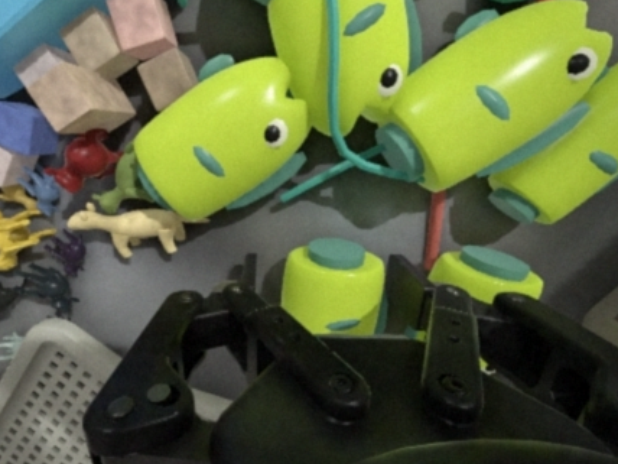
Operator: How far into the scene is the small toy cube seen at (x=81, y=36), counting from the camera?
Robot: Approx. 11.3 cm.
Operator: How far into the scene is the surface at (x=109, y=161), counting from the camera?
Robot: Approx. 13.0 cm.
Operator: How far into the scene is the surface at (x=353, y=276), counting from the camera?
Robot: Approx. 14.1 cm.
Operator: How far into the scene is the surface at (x=423, y=223), counting from the camera?
Robot: Approx. 17.7 cm.
